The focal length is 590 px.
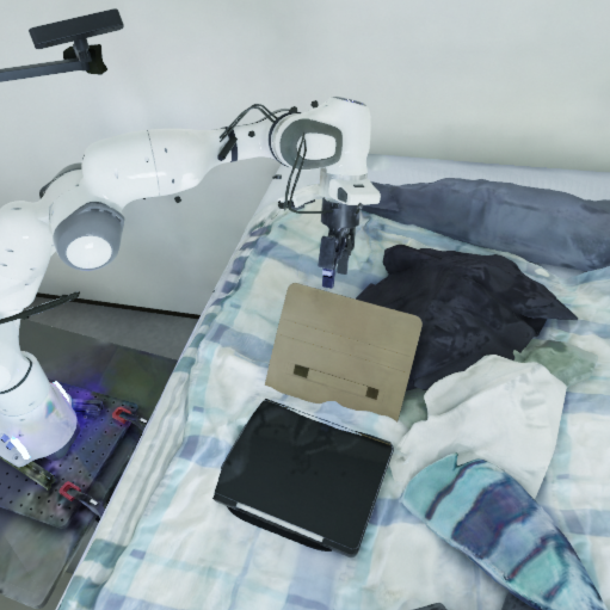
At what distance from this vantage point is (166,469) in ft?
3.651

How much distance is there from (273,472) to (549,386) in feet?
1.755

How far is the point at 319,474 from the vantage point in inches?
43.59

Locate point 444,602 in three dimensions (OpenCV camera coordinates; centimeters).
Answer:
(21.7, 45.8, 95.5)

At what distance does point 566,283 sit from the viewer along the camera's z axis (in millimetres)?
1406

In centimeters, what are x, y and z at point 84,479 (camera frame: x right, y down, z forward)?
(-47.9, 37.3, 131.7)

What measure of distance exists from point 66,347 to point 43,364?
0.227 feet

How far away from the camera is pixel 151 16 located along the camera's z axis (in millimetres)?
1688

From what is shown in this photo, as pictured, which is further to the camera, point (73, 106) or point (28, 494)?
point (73, 106)

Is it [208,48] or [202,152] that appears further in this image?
[208,48]

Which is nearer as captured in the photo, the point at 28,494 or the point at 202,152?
the point at 202,152

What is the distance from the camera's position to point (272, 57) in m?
1.701

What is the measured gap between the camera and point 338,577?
3.255 ft

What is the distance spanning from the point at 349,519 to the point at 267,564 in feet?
0.504

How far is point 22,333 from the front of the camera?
1638 millimetres

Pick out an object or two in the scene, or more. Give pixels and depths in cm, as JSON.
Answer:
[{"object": "teal striped cloth", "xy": [547, 578], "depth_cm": 88.2}, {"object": "black tablet", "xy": [306, 470], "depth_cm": 111.3}, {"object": "white cloth", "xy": [466, 411], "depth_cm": 110.3}]

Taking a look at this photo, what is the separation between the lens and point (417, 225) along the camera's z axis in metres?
1.560

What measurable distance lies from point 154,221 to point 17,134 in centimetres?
57.7
